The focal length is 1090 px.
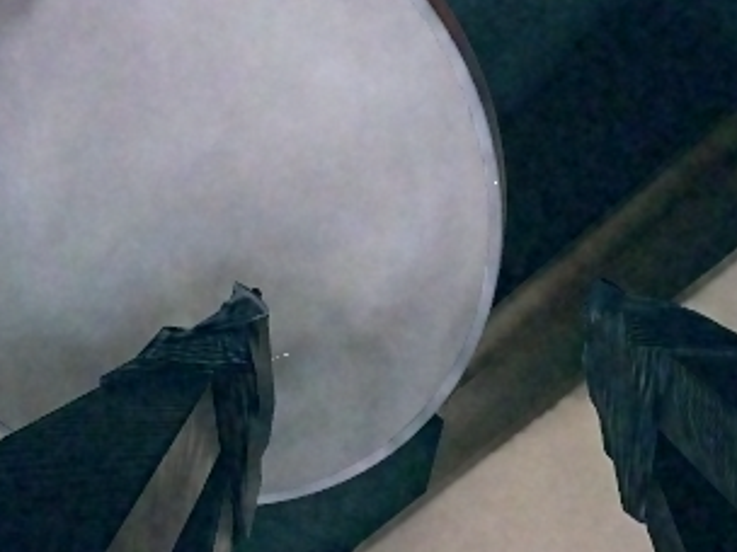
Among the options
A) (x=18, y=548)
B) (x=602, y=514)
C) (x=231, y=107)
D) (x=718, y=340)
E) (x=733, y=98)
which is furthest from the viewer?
(x=733, y=98)

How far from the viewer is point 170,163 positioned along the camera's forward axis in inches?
8.07

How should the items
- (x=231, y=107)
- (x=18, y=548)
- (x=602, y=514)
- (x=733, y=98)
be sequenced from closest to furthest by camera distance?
1. (x=18, y=548)
2. (x=231, y=107)
3. (x=602, y=514)
4. (x=733, y=98)

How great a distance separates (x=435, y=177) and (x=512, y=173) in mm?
152

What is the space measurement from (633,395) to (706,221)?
0.18 m

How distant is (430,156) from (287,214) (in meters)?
0.03

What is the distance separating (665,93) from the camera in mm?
321

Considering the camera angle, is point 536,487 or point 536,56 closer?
point 536,487

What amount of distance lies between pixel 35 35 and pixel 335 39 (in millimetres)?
58

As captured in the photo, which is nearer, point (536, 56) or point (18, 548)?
point (18, 548)

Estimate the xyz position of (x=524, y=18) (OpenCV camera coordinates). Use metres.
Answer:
(0.046, -0.076, 0.320)

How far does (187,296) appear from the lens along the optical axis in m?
0.21

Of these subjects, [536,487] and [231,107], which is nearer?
[231,107]

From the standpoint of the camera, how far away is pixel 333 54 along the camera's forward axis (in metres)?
0.19

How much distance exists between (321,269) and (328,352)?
1.6 centimetres

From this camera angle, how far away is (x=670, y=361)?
11.7 centimetres

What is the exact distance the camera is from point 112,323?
22.0 cm

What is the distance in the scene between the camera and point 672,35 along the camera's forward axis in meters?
0.31

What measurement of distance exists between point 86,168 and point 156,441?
12.3cm

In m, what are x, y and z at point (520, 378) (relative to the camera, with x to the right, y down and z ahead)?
(0.044, 0.030, 0.321)

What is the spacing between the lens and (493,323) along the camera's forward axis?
1.145ft

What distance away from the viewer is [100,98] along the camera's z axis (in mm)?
202

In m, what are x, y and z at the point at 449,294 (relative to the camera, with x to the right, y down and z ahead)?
(0.014, 0.003, 0.192)
